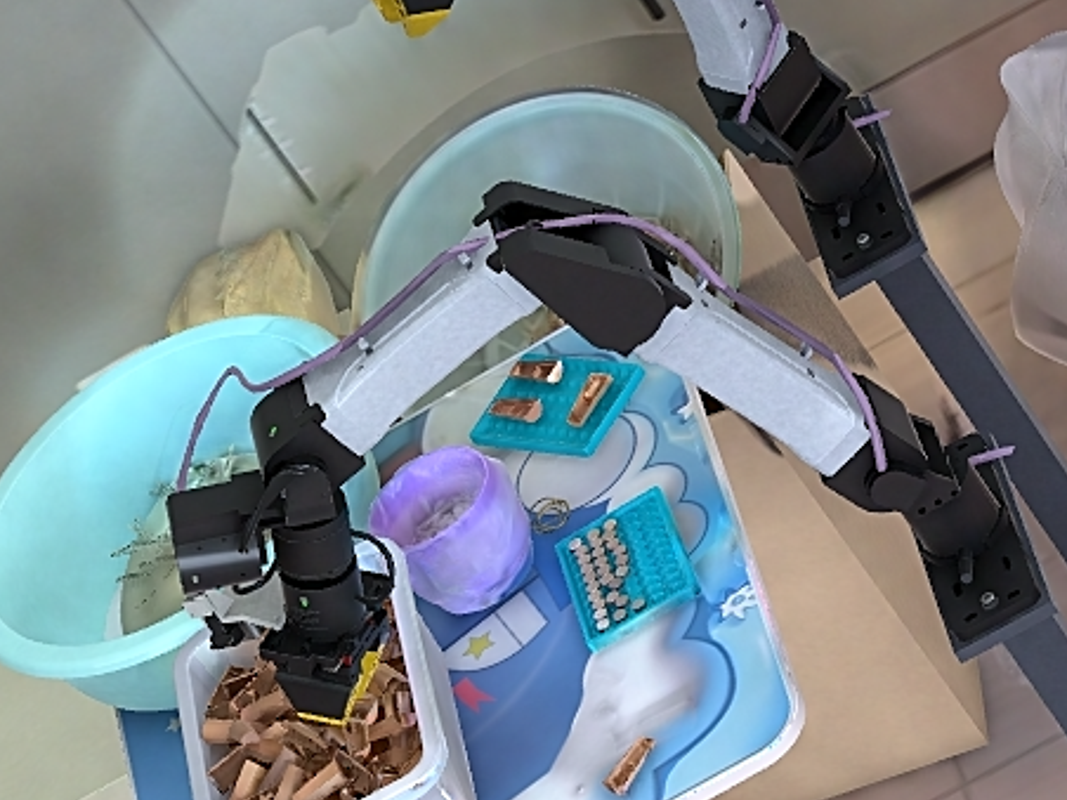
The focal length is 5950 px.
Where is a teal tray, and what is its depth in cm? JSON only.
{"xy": [638, 525], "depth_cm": 456.6}
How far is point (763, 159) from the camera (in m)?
4.658
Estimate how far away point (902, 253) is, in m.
4.621
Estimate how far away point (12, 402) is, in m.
5.565
